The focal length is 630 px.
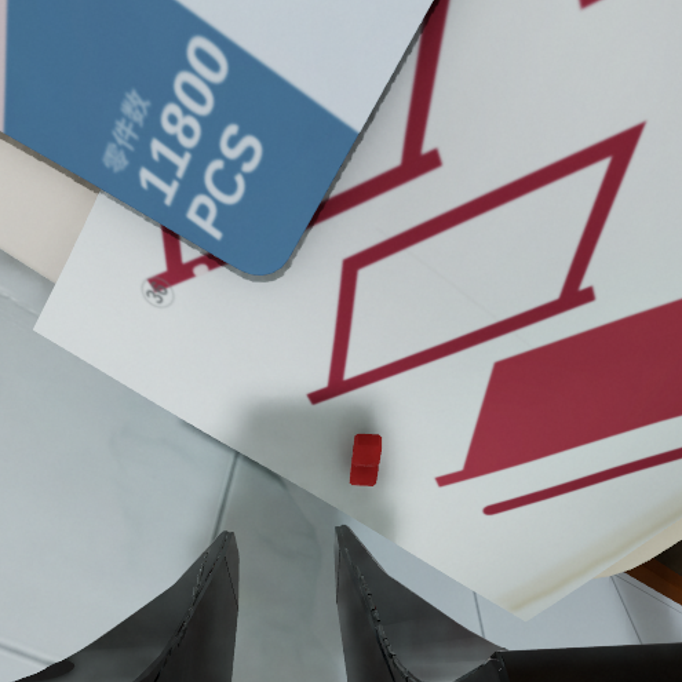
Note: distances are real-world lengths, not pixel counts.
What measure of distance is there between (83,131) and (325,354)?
0.249 ft

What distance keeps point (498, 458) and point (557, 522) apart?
3.5 cm

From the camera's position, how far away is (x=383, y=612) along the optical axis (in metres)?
0.089

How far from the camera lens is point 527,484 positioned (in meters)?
0.190

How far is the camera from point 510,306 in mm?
164

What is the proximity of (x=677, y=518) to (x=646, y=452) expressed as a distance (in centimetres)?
3.1

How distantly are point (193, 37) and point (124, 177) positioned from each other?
0.106 feet

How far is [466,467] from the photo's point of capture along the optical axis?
188 mm

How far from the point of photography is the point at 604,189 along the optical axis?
151 millimetres

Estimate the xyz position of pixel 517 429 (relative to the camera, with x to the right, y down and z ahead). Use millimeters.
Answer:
(51, 27, 181)

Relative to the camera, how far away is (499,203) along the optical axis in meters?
0.153

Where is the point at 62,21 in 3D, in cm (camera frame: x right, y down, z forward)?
(-5.5, -6.0, 13.6)

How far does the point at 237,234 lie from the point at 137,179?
0.081 ft

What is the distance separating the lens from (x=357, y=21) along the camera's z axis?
0.133 metres

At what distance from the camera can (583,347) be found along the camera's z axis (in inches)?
6.64

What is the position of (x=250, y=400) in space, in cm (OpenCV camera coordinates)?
(-2.6, 1.9, 18.0)

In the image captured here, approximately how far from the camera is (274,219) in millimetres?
151
